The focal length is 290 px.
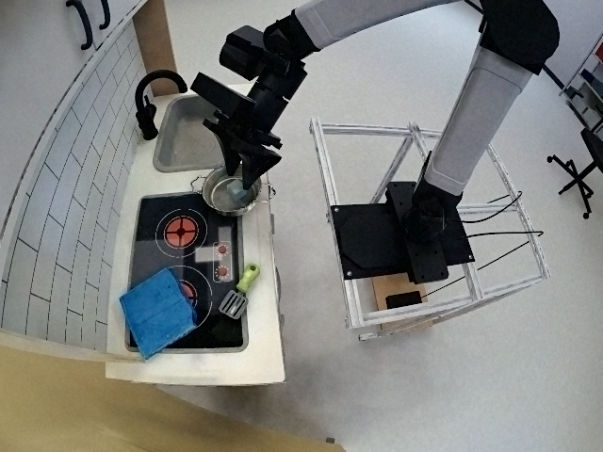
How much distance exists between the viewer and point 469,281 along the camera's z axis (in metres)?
0.49

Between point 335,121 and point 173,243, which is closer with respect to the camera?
point 173,243

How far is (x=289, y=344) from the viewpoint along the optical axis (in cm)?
101.6

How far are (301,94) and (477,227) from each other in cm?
132.0

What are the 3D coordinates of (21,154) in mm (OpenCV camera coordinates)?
(-218, -55, 141)

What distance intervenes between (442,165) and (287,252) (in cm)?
91.9

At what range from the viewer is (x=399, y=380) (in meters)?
0.98

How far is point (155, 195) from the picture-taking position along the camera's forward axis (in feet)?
1.56

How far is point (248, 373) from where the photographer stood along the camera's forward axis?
36.4 centimetres

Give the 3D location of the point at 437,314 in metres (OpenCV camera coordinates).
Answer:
(0.325, 0.213, 0.608)

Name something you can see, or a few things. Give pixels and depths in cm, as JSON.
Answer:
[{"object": "blue cloth", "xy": [162, 316], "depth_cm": 37.4}, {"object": "spatula", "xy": [244, 284], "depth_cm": 40.3}, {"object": "cube", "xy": [232, 188], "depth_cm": 46.6}]

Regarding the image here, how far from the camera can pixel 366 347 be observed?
1.03 metres

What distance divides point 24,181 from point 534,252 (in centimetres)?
89.0

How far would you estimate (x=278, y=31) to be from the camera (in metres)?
0.27

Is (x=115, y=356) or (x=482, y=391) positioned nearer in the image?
(x=115, y=356)

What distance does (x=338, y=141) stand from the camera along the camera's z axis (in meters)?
1.52

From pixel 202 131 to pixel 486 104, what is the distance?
0.61 meters

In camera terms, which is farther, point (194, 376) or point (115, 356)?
point (194, 376)
